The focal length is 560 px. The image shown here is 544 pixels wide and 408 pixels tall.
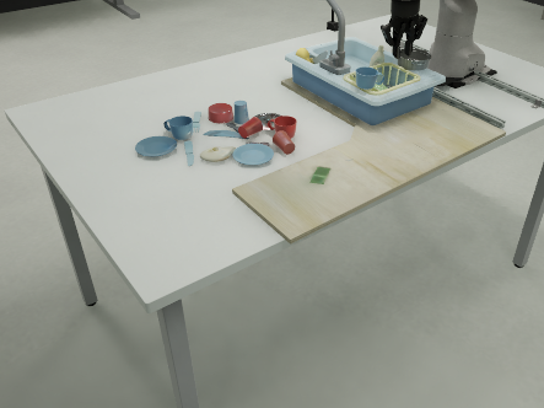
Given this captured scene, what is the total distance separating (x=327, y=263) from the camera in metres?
2.137

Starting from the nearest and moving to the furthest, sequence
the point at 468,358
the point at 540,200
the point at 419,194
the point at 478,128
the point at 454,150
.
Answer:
1. the point at 454,150
2. the point at 478,128
3. the point at 468,358
4. the point at 540,200
5. the point at 419,194

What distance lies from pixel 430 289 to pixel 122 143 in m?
1.209

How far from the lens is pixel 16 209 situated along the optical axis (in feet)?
8.101

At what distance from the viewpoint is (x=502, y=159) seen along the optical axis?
8.948 feet

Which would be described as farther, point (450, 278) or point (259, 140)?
point (450, 278)

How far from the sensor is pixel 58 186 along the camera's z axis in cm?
129.0

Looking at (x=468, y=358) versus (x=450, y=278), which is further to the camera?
(x=450, y=278)

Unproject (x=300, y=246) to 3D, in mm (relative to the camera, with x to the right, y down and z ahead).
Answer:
(114, 169, 2224)

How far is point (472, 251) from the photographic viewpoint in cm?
217.1

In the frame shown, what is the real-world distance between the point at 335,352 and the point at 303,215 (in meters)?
0.800

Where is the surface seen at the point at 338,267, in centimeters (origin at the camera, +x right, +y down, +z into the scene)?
(25.4, 24.2, 211.9)

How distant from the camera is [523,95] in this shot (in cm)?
159.6

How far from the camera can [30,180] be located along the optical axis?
2654mm

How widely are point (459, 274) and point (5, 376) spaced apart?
157.4 cm

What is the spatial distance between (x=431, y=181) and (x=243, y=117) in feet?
4.499

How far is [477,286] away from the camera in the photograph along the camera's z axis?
6.596 ft
